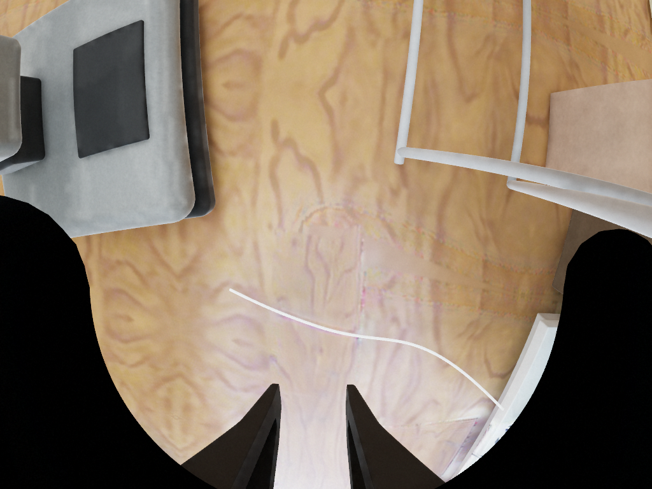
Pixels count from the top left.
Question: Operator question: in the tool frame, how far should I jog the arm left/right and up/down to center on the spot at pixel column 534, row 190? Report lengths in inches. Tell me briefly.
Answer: The gripper should go 12.2in to the right and 1.4in up.

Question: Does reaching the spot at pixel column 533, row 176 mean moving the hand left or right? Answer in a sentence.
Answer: With the gripper as reference, the spot at pixel column 533, row 176 sits to the right.

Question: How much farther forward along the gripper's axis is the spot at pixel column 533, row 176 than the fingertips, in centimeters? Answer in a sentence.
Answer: Along the tool axis, the spot at pixel column 533, row 176 sits beyond the tool tip by 23.8cm.

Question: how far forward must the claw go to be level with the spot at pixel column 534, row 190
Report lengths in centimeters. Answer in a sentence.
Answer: The spot at pixel column 534, row 190 lies ahead of the gripper tips, along the gripper axis, by 30.9cm.

